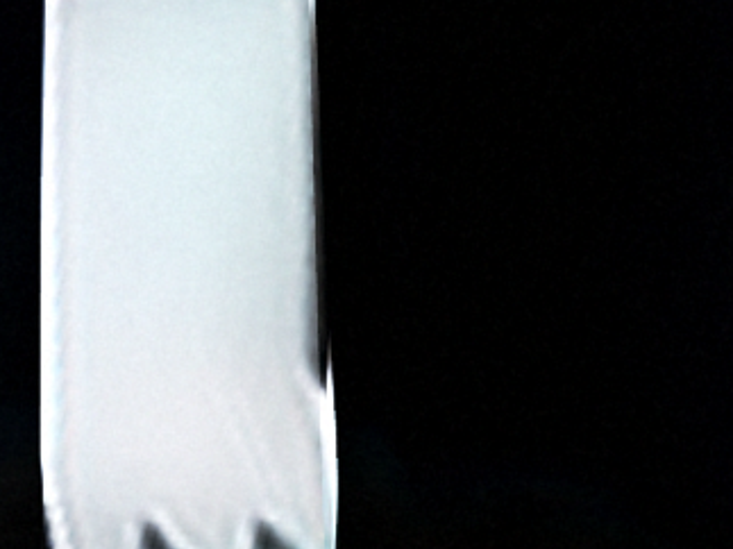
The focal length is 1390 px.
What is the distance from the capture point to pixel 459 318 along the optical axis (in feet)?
0.57

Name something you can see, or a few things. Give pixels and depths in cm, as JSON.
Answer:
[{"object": "white adapter", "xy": [178, 348], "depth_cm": 15.2}]

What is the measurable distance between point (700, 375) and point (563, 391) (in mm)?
18

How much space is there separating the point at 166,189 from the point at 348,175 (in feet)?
0.10

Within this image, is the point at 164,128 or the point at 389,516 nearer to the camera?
the point at 164,128

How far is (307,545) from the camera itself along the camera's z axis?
153 millimetres

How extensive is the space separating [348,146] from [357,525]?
47mm

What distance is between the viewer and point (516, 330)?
0.17m

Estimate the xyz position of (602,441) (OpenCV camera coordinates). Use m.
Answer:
(0.029, 0.020, 0.170)

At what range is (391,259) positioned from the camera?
174 millimetres

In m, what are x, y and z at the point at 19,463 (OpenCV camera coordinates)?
(-0.043, 0.024, 0.175)

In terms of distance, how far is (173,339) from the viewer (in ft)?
0.50

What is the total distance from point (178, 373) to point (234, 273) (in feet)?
0.04

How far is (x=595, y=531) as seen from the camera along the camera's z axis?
0.552ft

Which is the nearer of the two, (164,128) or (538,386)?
(164,128)

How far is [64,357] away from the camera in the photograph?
0.15m

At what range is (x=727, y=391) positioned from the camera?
15.8cm
